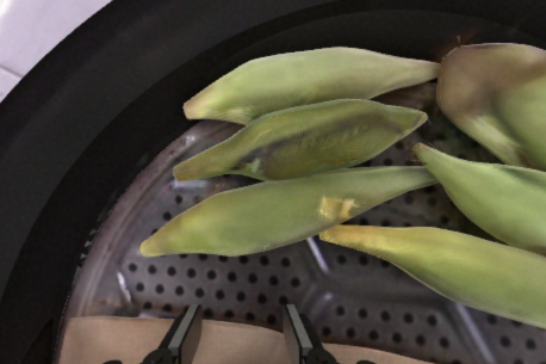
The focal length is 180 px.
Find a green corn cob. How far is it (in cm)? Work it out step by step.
Pixel: (237, 98)
Edge pixels: (183, 106), (412, 58)
Apparent size = √((412 - 183)² + (106 - 58)²) = 234 px
Actual size ≈ 16.5 cm
Distance = focal length · actual size / apparent size = 180 · 16.5 / 234 = 12.7 cm
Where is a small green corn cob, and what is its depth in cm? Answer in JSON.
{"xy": [302, 145], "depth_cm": 10.5}
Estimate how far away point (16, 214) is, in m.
0.115
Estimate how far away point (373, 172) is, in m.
0.123
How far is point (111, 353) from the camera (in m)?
0.134
